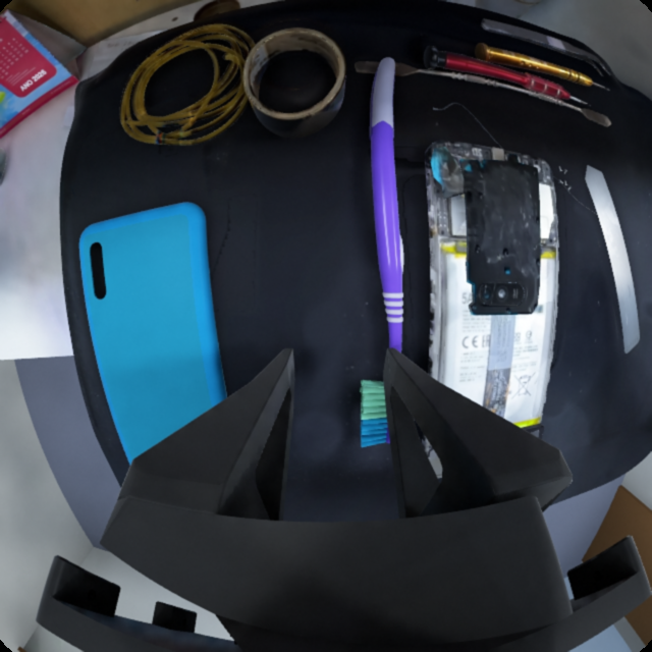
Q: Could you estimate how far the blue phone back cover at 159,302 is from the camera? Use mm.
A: 122 mm
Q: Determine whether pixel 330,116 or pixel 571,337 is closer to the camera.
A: pixel 330,116
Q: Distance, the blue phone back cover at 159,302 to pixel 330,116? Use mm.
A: 108 mm
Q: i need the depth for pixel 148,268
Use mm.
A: 119 mm
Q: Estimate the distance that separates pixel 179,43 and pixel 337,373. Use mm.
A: 178 mm
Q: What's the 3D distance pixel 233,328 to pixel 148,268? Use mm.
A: 47 mm
